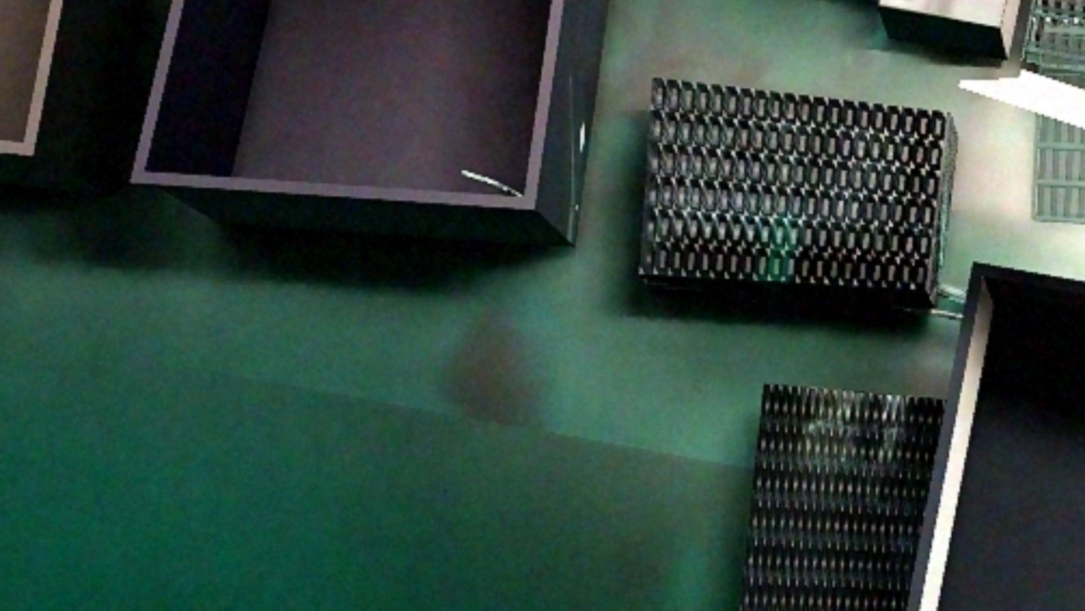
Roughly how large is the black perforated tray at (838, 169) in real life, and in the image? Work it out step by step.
Actual size ≈ 30.8 cm
Edge pixels: (645, 186), (950, 207)
Size in pixels = √((950 − 645)² + (207 − 186)²) = 306 px
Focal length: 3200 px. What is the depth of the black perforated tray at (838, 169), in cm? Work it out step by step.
Depth = focal length × actual size ÷ size in pixels = 3200 × 30.8 ÷ 306 = 322.1 cm
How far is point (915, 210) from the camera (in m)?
3.187
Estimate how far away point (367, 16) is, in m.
3.413
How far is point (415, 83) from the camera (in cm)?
339.2
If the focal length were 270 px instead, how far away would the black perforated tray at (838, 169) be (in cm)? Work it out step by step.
Depth = focal length × actual size ÷ size in pixels = 270 × 30.8 ÷ 306 = 27.2 cm
